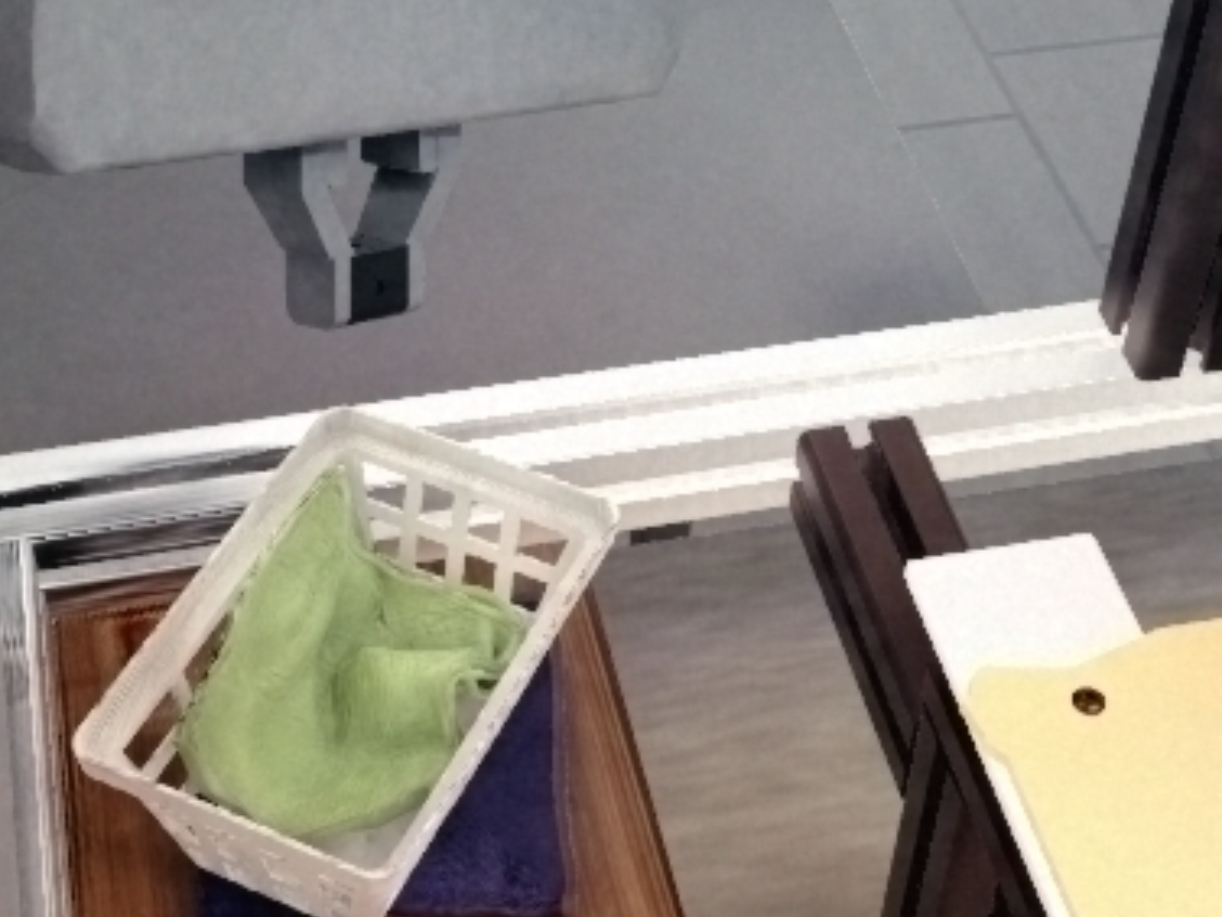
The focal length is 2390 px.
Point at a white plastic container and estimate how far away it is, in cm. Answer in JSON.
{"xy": [378, 860], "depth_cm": 68.5}
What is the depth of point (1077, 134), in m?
2.361
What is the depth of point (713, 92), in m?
1.186
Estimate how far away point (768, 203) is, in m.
1.125
